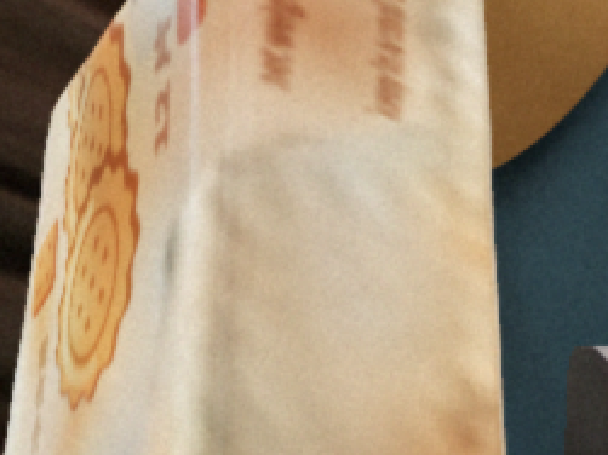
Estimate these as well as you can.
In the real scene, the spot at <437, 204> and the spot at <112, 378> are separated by 4.4 centimeters, point to point.
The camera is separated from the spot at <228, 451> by 8.2 centimeters.
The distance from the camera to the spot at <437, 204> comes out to 10.1 centimeters.
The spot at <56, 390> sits 13.2 centimeters from the camera.
